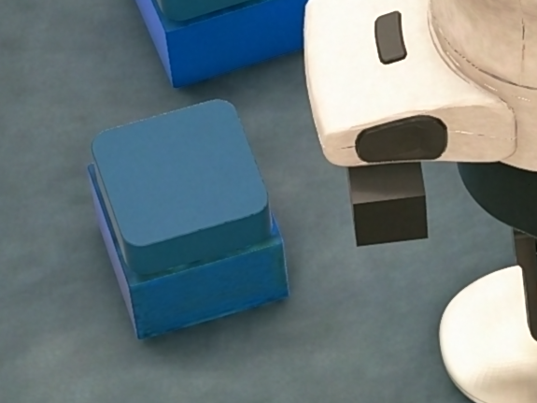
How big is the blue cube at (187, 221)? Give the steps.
Actual size ~ 8.2 cm
Endpoints: (156, 115), (215, 317)
Size in pixels = sqrt((215 - 156)**2 + (317 - 115)**2) = 210 px
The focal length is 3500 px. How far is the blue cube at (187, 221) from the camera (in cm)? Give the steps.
Depth = focal length * actual size / size in pixels = 3500 * 8.2 / 210 = 136.7 cm
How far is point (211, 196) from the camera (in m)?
1.339
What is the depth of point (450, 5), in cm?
115.8
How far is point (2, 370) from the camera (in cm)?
136.6
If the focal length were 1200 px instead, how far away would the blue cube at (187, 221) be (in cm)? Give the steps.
Depth = focal length * actual size / size in pixels = 1200 * 8.2 / 210 = 46.9 cm
